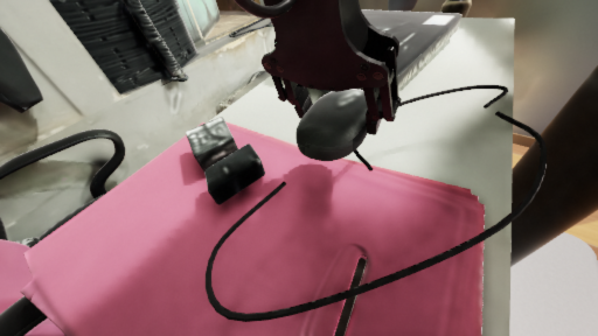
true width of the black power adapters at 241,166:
6.6cm
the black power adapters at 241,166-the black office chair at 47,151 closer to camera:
The black power adapters
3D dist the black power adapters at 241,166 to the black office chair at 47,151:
74.9cm
